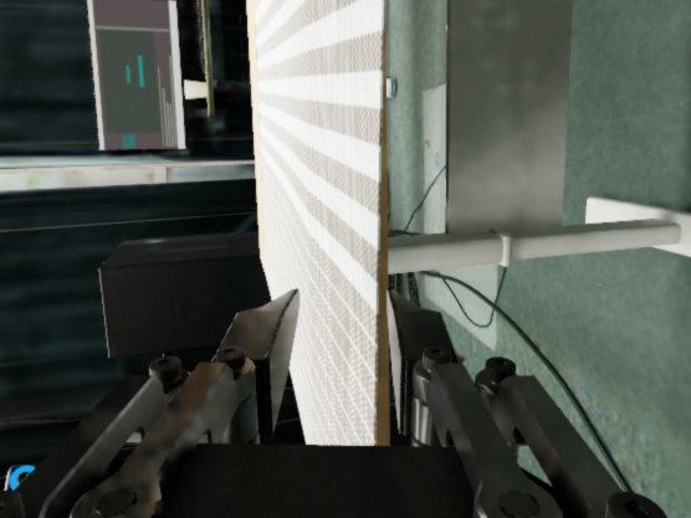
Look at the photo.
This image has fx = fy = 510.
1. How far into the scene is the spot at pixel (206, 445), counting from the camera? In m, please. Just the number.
0.09
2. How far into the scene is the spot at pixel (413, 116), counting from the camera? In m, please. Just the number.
1.77
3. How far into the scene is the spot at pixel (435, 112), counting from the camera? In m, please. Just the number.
1.58
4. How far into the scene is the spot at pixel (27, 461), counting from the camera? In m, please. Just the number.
1.61
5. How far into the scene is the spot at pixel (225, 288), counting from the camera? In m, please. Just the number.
1.90
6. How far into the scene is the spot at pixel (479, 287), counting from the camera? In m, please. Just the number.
1.42
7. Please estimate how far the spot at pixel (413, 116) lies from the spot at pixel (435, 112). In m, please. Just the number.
0.20
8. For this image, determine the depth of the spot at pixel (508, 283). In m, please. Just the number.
1.26
